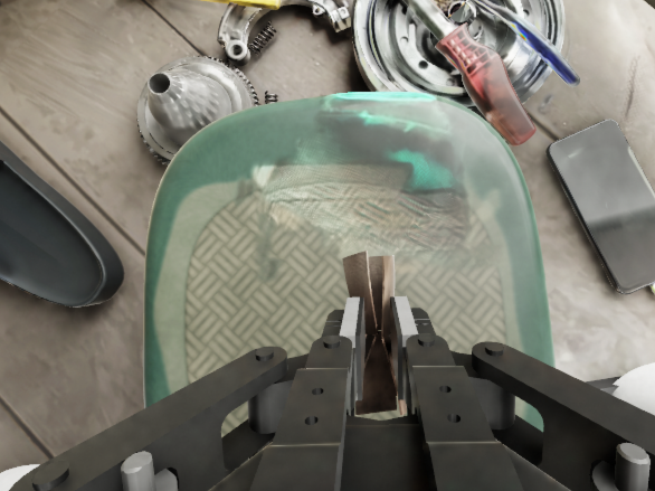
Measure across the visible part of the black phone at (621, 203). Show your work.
Actual size ≈ 7.3 cm
Opposite edges: (581, 224), (652, 188)
Apparent size = √((652 − 581)² + (224 − 188)²) = 80 px
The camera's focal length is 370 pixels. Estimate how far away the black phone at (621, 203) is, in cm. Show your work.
Distance = focal length × actual size / apparent size = 370 × 7.3 / 80 = 33.8 cm
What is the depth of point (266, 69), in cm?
36.3
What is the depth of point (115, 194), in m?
0.351
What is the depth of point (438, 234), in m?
0.228
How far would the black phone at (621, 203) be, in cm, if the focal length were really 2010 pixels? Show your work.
Distance = focal length × actual size / apparent size = 2010 × 7.3 / 80 = 183.4 cm
